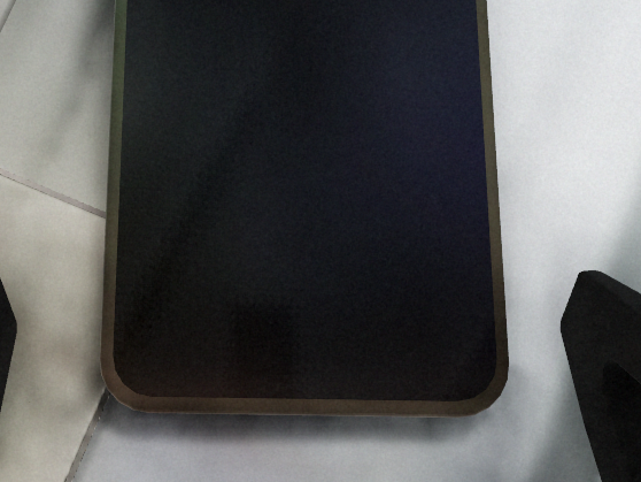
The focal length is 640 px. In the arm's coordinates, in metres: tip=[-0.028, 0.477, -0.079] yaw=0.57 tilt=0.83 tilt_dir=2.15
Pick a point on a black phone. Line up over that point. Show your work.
Black phone: pixel (286, 132)
Spot straight below the gripper: (280, 299)
Offset right in the image ≈ 0.002 m
Offset up in the image ≈ 0.032 m
Image right, in the arm's axes = (cos(yaw), sin(yaw)) = (cos(0.57), sin(0.57)) = (0.842, 0.540)
Image up, in the arm's axes = (-sin(yaw), cos(yaw)) = (-0.540, 0.842)
Move = offset right · image right + offset up · image up = 0.002 · (0.842, 0.540) + 0.032 · (-0.540, 0.842) = (-0.016, 0.028) m
New position = tip + move = (-0.028, 0.477) + (-0.016, 0.028) = (-0.044, 0.505) m
Length of the move = √((-0.016)² + 0.028²) = 0.032 m
Lined up before moving (within 0.02 m)? 0.032 ≥ 0.02, so no
